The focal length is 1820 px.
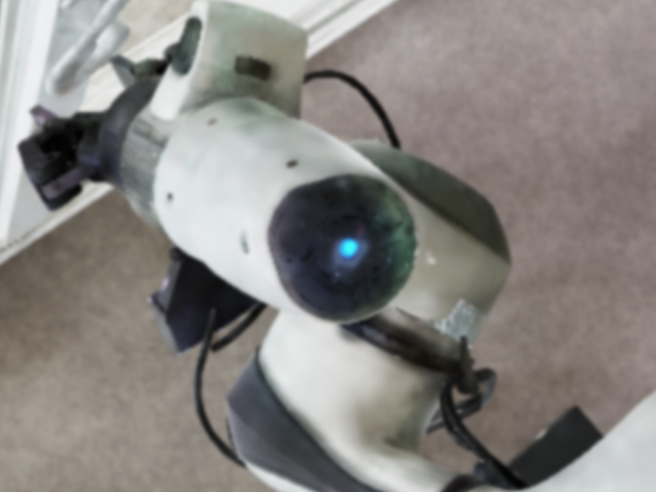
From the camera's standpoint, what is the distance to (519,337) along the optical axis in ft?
7.324

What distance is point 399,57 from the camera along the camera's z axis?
225.7cm

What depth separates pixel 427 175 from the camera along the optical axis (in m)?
0.903

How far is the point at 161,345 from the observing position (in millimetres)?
2140

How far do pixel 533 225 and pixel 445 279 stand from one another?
1385 millimetres

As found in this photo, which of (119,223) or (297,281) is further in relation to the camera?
(119,223)

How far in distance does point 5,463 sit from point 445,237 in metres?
1.295

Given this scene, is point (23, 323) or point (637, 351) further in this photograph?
point (637, 351)

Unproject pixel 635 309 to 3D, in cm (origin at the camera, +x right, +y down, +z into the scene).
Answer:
(38.0, 7.8, 226.9)

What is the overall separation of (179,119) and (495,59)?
4.579 feet

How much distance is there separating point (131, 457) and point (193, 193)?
1271 mm

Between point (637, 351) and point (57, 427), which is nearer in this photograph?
point (57, 427)

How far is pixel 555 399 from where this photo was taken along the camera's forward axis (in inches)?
87.77

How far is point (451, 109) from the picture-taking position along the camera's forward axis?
7.415 ft

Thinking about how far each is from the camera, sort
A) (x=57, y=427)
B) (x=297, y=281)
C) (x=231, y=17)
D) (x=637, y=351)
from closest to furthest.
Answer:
(x=297, y=281), (x=231, y=17), (x=57, y=427), (x=637, y=351)

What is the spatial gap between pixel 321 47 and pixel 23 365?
1.720 ft

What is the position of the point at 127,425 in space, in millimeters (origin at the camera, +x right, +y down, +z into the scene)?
(-235, 210, 2117)

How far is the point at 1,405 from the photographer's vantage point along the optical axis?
6.859 ft

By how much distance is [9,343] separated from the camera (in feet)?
6.901

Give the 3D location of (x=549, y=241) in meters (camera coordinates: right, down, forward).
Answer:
(0.272, -0.006, 2.259)

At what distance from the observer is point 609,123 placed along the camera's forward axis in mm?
2300

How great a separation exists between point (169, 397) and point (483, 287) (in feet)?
4.122

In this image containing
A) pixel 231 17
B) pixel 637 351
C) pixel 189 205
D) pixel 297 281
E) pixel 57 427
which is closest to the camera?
pixel 297 281
